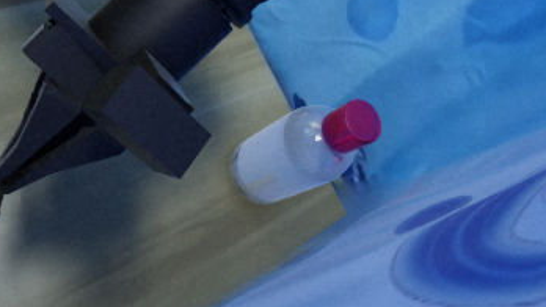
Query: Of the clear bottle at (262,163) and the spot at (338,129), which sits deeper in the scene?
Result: As for the clear bottle at (262,163) and the spot at (338,129), the farther away is the clear bottle at (262,163).
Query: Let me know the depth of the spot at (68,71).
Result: The camera's distance to the spot at (68,71) comes out to 236 millimetres.
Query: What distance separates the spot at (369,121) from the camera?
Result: The distance between the lens and the spot at (369,121) is 444 millimetres.
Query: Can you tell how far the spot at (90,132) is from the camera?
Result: From where the picture was taken, the spot at (90,132) is about 255 millimetres away.
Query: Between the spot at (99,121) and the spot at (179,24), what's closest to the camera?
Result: Out of the spot at (99,121) and the spot at (179,24), closest to the camera is the spot at (99,121).
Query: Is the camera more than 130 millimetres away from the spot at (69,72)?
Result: yes
